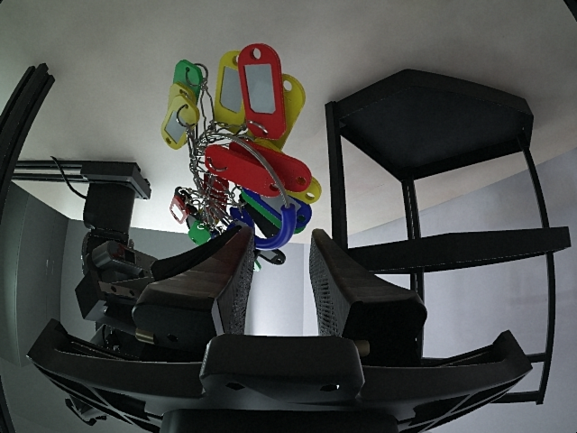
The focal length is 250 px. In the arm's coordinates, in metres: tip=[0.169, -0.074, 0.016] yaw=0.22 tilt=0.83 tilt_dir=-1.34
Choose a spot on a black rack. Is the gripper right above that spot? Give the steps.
Black rack: pixel (409, 139)
Where the gripper would land: (283, 211)
Offset right in the image ≈ 0.167 m
Offset up in the image ≈ -0.127 m (as if seen from straight overhead; perspective puts the point's pixel above the landing spot)
Image right, in the arm's axes = (cos(yaw), sin(yaw)) = (cos(0.22), sin(0.22)) = (0.976, 0.218)
Image up, in the arm's axes = (-sin(yaw), cos(yaw)) = (-0.218, 0.976)
Move = offset right · image right + offset up · image up = 0.167 · (0.976, 0.218) + (-0.127) · (-0.218, 0.976) = (0.191, -0.088) m
New position = tip + move = (0.169, -0.074) + (0.191, -0.088) = (0.360, -0.162) m
Length of the move = √(0.191² + (-0.088)²) = 0.210 m
Lined up (within 0.02 m)? 0.210 ≥ 0.02, so no
